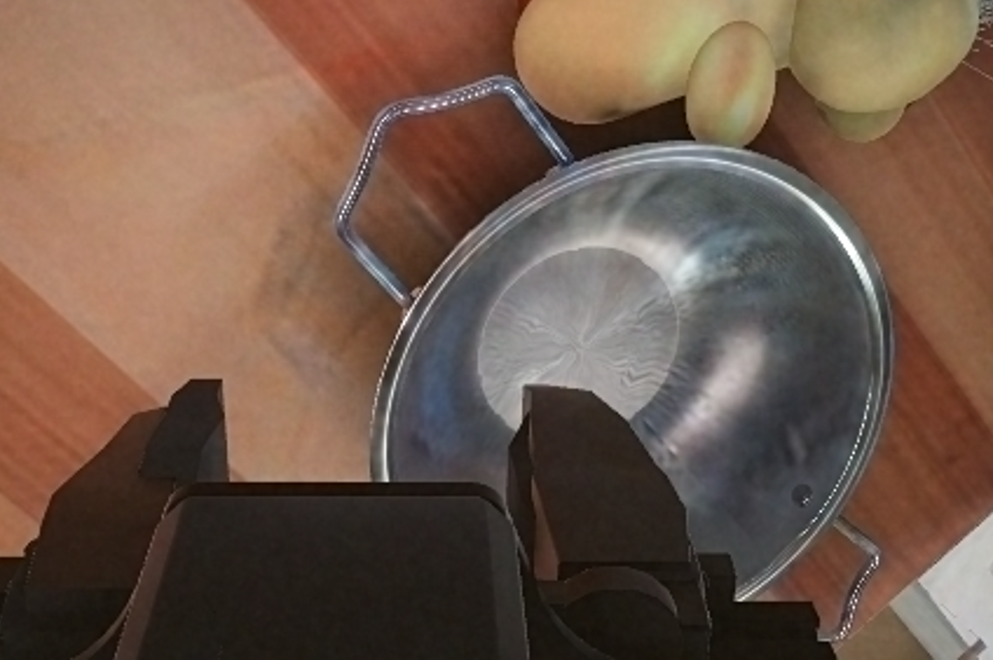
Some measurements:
In the camera picture, the jaws need to travel toward point [268, 52] by going up.
Seen from the wrist camera, the silver metal pan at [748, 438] is offset from the fingertips by 7 cm to the right.
The straight-line distance between the gripper tips and point [682, 31] is 9 cm.
Relative to my fingers, point [268, 52] is on my left.
The distance from the camera to the silver metal pan is 25 cm.
